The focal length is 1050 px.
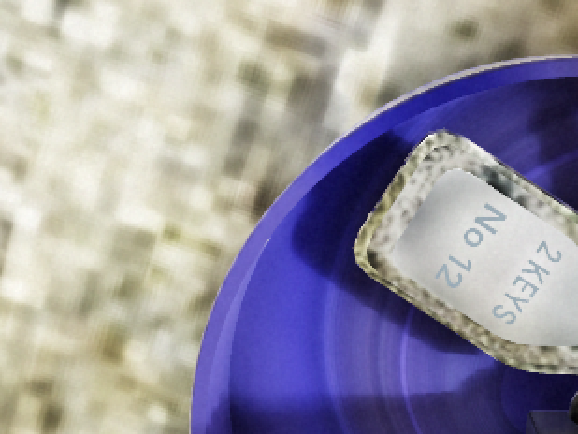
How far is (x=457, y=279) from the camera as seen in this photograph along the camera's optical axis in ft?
0.51

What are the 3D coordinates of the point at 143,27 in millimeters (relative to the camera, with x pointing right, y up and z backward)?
(-22, 29, -171)

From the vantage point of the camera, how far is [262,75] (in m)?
0.17

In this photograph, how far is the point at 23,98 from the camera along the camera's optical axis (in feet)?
0.58

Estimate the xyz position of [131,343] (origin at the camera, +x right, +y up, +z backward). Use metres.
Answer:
(-0.027, -0.022, -0.181)

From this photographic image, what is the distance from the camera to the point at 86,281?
0.18 metres

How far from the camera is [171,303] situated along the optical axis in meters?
0.18

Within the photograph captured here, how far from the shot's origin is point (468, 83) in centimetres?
14.3

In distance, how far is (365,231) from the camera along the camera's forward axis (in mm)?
158

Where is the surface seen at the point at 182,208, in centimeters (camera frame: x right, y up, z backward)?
(-1.7, 0.1, -17.6)

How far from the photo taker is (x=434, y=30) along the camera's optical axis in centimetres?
16.6

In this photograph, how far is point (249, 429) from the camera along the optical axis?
17.7cm
